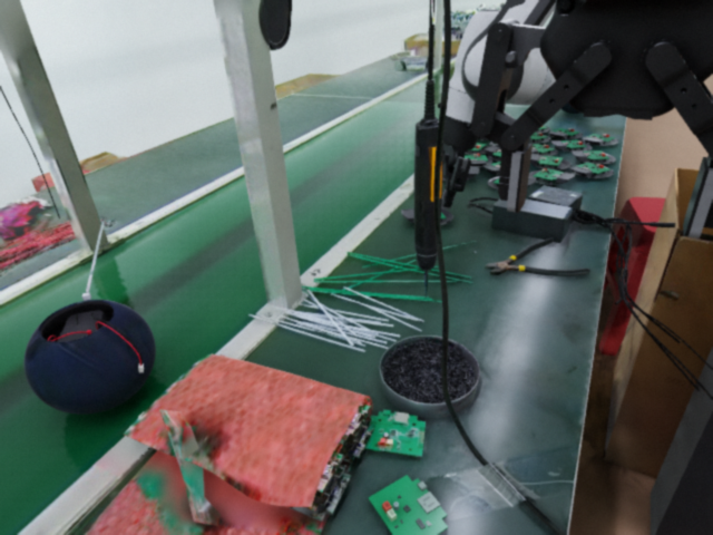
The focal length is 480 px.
[request] Is the black cable at [448, 7] in front of the spot at pixel [418, 156], as seen from the camera?
[reply] Yes.
[request] Can you tell me which is farther away, the dark blue round shell at [100, 369] or the green circuit board at [408, 513]?
[reply] The dark blue round shell.
[request] Tell me the distance between the camera and the spot at pixel [137, 158].
[reply] 139.5 centimeters.
[request] Could you tell me how far apart the dark blue round shell at [100, 369] and the black cable at [448, 7] really are?
[reply] 48.4 centimeters.
